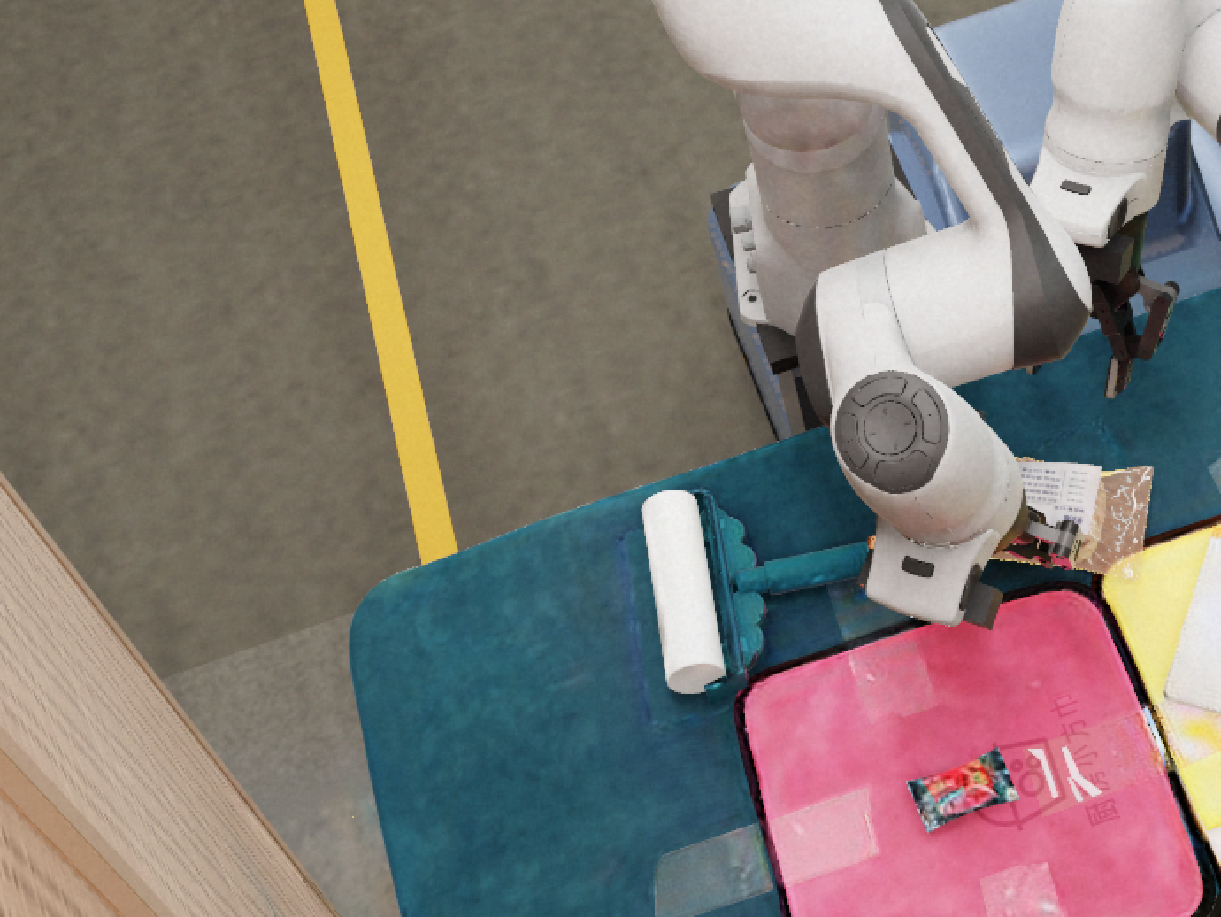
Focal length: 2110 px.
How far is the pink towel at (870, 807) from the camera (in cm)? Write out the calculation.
Actual size ≈ 38.2 cm
Edge pixels: (654, 883), (1155, 708)
Size in the image = √((1155 − 654)² + (883 − 708)²) = 531 px
Distance from the camera = focal length × actual size / size in the image = 2110 × 38.2 / 531 = 151.8 cm
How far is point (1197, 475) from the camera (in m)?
1.662
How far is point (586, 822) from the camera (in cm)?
153.8
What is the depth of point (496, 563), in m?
1.688
